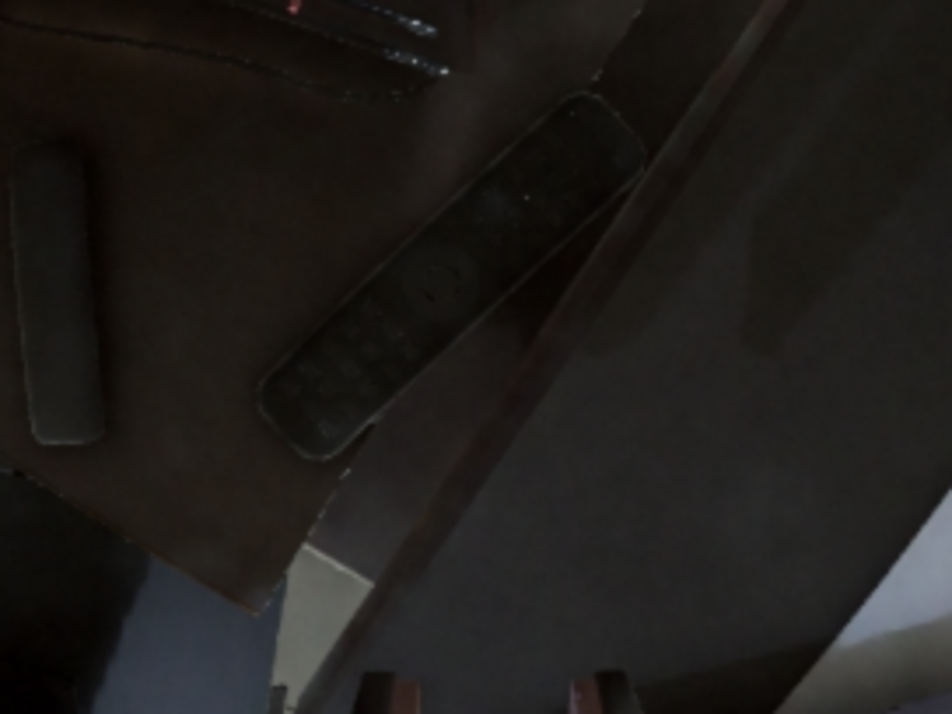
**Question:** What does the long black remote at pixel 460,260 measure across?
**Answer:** 4.4 centimeters

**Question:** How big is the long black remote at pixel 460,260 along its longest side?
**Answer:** 19.3 centimeters

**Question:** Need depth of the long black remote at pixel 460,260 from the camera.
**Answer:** 36.2 centimeters

